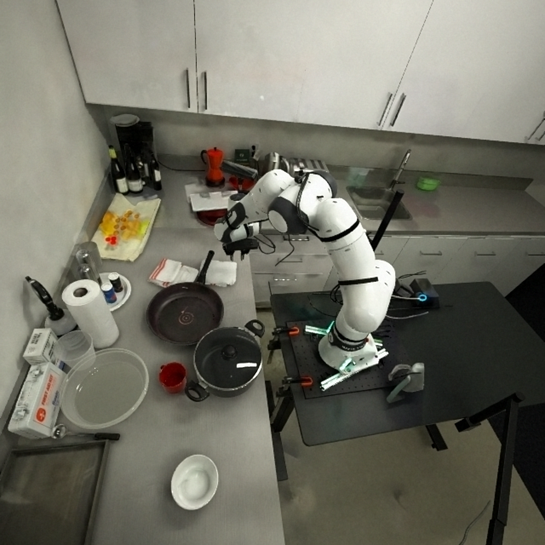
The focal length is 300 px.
<question>Which is farther out, the dark frying pan at pixel [174, 323] or the glass pot lid at pixel [220, 359]?</question>
<answer>the dark frying pan</answer>
<question>Range to pixel [140, 54], in feet?</question>
<answer>4.4 feet</answer>
<question>Please tell me the depth of the patterned cloth at pixel [117, 228] as seen from the camera. [feet]</question>
<answer>5.2 feet</answer>
